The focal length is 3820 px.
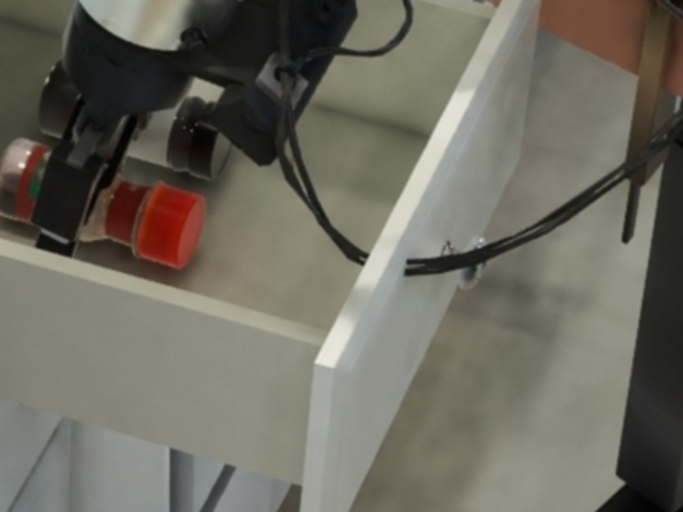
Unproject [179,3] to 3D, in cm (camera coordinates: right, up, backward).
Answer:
(-8.4, 13.0, -197.9)

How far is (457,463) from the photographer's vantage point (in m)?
3.09

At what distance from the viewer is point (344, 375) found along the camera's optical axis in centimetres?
194.2

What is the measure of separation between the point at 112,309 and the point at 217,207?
203 millimetres

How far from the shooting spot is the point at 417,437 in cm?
311.4

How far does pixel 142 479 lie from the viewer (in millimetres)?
2594

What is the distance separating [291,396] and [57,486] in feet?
1.94

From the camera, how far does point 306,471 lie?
1.98 meters

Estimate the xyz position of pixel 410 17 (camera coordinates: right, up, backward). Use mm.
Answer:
(38, 131, -2096)

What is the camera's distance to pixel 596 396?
316.4 cm

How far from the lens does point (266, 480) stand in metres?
2.84

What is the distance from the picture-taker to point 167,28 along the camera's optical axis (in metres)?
1.99

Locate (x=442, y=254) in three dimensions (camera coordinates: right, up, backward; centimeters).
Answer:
(5.6, 0.1, -210.6)

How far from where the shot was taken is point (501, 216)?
3.33 metres
